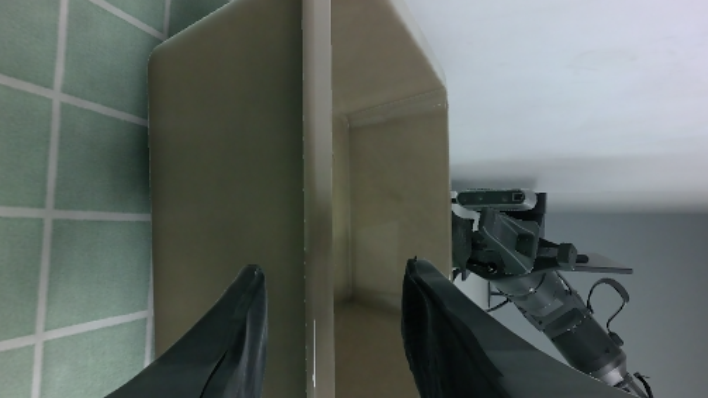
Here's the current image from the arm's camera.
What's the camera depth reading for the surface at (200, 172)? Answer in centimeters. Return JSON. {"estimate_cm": 16.2}
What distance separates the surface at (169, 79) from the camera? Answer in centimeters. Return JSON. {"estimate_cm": 17.0}
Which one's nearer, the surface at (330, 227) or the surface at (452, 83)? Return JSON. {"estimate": "surface at (330, 227)"}
